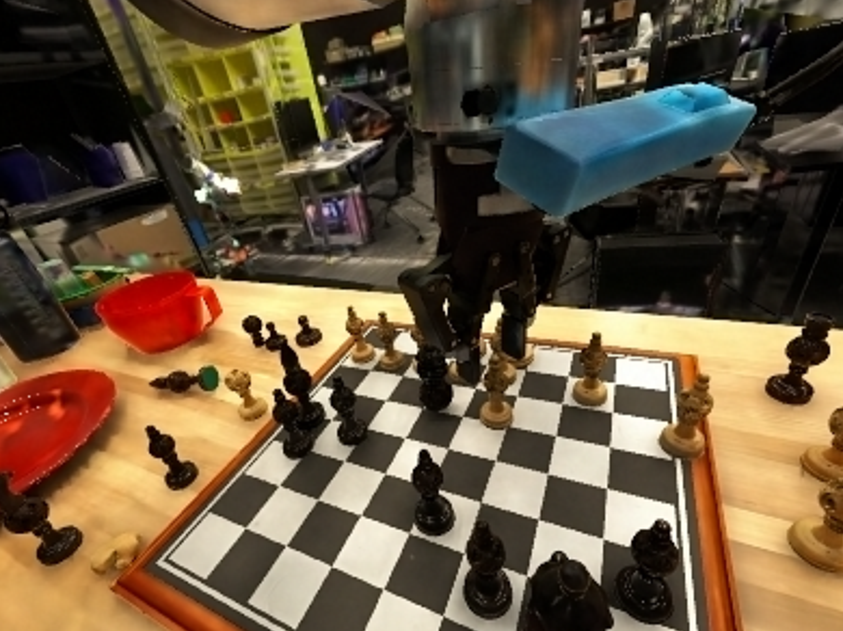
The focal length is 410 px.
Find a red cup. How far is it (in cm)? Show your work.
Location: (148, 320)
Opposite edges: (114, 334), (209, 287)
Apparent span = sqrt((209 - 114)**2 + (334 - 287)**2) = 106 px
True span ~ 14.3 cm
Distance = focal length * true span / apparent span = 410 * 14.3 / 106 = 55.3 cm
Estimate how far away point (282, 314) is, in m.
0.644
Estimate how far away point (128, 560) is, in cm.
31.4
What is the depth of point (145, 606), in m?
0.274
